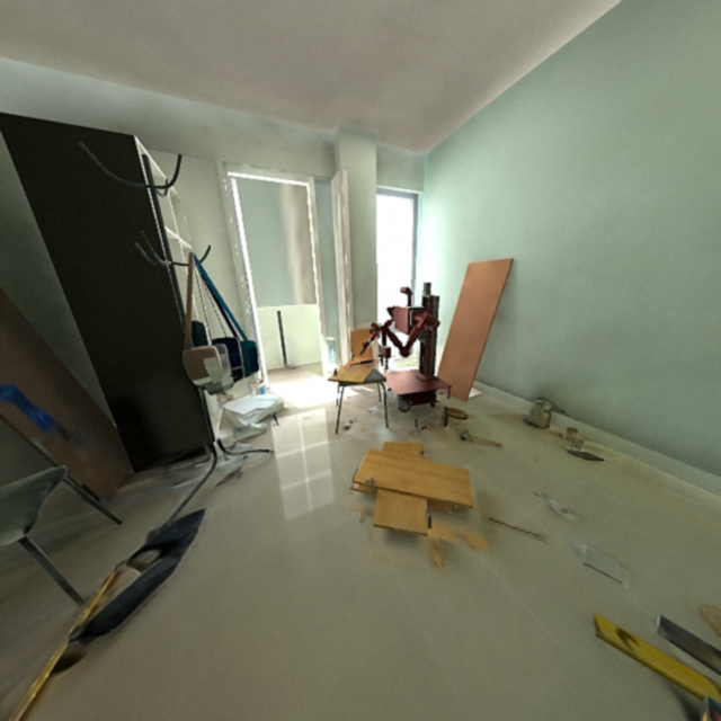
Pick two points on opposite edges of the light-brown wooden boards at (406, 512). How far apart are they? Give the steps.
Actual span: about 28.7 cm
Endpoints: (375, 507), (431, 517)
Span in pixels = sqrt((431 - 375)^2 + (517 - 507)^2) = 57 px
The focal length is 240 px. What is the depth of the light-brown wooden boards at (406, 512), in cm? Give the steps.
Distance from the camera = focal length * actual span / span in pixels = 240 * 28.7 / 57 = 120.8 cm
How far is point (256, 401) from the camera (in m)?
2.381
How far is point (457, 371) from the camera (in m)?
2.571
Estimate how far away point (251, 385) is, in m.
2.643
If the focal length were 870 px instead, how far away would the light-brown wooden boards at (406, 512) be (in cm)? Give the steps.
Distance from the camera = focal length * actual span / span in pixels = 870 * 28.7 / 57 = 438.1 cm
